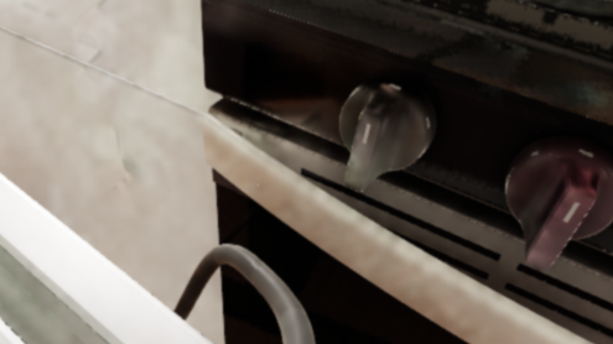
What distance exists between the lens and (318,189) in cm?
26.8

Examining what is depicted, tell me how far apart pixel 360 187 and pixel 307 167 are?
0.267 feet

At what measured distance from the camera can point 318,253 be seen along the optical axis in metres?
0.35

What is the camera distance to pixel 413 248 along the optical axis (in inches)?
9.46

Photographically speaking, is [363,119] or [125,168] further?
[125,168]

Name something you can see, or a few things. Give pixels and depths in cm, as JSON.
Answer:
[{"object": "stove knob", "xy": [555, 204], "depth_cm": 18.5}]

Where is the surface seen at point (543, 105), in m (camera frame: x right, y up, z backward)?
(0.114, 0.032, -0.205)

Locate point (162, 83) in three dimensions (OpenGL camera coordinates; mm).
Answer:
(-135, 84, -426)

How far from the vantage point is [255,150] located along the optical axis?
0.29m

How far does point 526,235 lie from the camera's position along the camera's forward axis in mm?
212

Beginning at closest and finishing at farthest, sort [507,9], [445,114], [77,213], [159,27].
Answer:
[507,9]
[445,114]
[159,27]
[77,213]

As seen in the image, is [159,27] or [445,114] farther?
[159,27]

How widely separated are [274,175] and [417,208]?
9.3 cm

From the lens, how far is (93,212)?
2.175 feet

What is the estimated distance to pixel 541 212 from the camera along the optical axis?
201mm

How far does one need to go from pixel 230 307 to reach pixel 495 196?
1.085ft

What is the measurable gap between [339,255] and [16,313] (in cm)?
18.3

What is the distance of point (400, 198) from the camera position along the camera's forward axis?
277 millimetres
